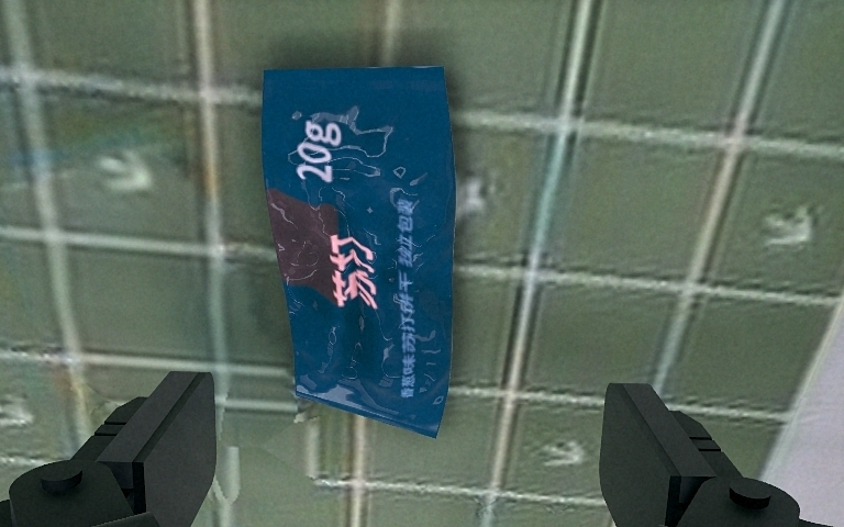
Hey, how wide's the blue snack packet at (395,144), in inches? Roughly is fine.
2 in
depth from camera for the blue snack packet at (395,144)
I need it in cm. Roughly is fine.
22 cm
